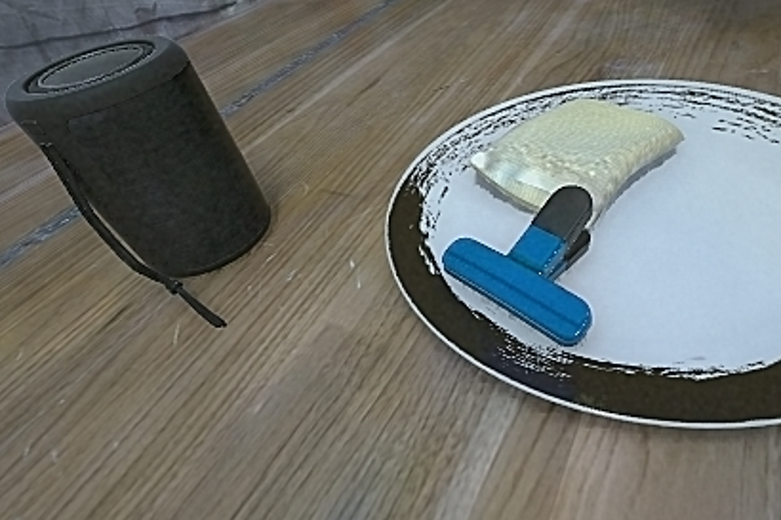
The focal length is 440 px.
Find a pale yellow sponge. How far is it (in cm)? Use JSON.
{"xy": [606, 149], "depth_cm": 23.5}
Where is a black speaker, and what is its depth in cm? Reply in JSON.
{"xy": [141, 138], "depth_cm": 19.9}
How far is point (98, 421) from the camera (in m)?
0.199
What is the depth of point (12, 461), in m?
0.191
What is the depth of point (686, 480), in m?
0.149
